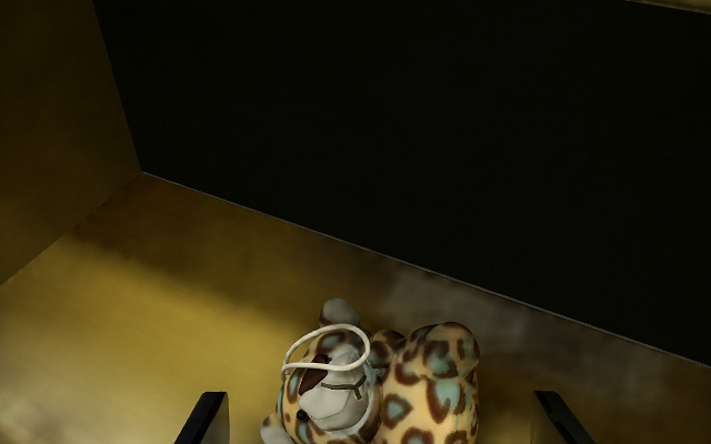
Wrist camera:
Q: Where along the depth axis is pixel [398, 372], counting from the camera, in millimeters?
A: 184 millimeters.
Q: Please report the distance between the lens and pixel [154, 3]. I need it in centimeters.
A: 24.0 centimeters.
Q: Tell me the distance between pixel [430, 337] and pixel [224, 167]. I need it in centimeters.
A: 13.6 centimeters.
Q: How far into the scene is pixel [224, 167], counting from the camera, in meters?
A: 0.277 meters.
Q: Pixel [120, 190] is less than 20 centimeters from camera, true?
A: No.
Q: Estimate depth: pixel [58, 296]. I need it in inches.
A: 9.9 inches.
